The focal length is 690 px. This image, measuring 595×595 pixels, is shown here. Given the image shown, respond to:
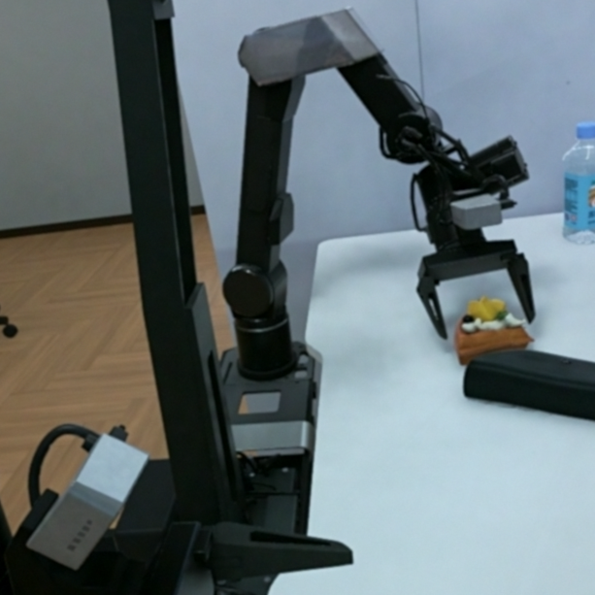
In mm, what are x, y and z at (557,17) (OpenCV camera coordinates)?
(401, -431, 1060)

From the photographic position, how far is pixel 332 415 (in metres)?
0.695

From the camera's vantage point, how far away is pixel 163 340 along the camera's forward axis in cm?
59.7

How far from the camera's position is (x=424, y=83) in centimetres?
111.9

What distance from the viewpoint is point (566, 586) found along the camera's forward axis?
17.96 inches

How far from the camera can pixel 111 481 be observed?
28.0 centimetres

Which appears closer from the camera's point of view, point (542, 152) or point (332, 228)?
point (542, 152)

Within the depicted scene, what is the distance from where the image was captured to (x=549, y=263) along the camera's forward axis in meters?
0.975

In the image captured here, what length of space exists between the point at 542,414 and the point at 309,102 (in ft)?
2.312

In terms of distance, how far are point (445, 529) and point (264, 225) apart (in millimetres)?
483

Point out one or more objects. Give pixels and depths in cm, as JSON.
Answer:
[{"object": "clear water bottle", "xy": [588, 193], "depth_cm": 98.6}, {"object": "black folded pouch", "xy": [577, 393], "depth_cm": 61.4}]

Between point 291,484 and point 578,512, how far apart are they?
13.65 inches

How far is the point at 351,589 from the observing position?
0.483m

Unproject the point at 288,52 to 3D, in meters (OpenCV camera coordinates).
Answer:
(-0.010, -0.274, 0.777)

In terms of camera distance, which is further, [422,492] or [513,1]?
[513,1]

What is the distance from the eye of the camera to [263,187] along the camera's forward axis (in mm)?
867

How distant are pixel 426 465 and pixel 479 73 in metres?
0.739

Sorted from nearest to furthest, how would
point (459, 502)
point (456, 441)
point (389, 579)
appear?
point (389, 579)
point (459, 502)
point (456, 441)
